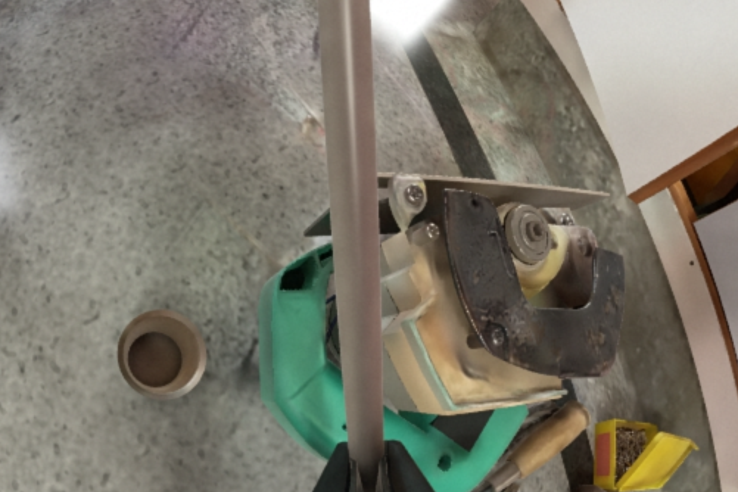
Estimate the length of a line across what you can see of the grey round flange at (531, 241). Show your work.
Physical size ≈ 2.9 cm
Endpoints: (515, 208), (541, 260)
Size in pixels = √((541 − 515)² + (260 − 208)²) = 58 px
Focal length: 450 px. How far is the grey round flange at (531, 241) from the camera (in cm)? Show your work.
Depth = focal length × physical size / size in pixels = 450 × 2.9 / 58 = 22.5 cm
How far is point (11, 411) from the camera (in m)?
0.238
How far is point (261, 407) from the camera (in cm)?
32.0
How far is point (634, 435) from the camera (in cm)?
46.4
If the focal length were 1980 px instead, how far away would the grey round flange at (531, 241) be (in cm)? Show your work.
Depth = focal length × physical size / size in pixels = 1980 × 2.9 / 58 = 99.0 cm
